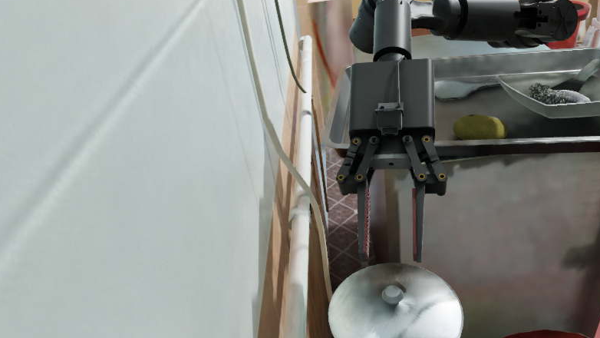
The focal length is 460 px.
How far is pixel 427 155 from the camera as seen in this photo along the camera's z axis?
476 mm

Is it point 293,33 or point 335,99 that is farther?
point 293,33

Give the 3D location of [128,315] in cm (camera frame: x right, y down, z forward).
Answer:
(-8.0, 6.8, 21.5)

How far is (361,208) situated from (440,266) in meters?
0.597

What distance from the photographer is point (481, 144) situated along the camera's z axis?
0.785 m

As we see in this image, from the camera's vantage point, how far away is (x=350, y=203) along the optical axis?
1.977 m

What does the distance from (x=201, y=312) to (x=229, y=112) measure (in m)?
0.201

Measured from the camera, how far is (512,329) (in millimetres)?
1104

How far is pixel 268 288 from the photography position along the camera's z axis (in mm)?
542

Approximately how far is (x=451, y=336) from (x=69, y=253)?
338mm

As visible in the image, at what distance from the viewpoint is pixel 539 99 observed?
0.870 metres

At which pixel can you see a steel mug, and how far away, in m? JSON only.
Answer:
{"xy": [386, 319], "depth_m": 0.420}

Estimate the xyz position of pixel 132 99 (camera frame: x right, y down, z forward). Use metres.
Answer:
(-0.088, -0.036, 0.242)

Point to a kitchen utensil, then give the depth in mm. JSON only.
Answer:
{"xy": [591, 67], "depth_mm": 930}

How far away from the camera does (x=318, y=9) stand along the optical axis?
204.9 centimetres

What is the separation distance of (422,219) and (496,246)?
0.594 metres

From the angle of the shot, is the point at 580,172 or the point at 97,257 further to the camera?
the point at 580,172

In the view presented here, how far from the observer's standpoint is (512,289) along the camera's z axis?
3.359 feet

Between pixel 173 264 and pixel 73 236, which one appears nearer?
pixel 73 236
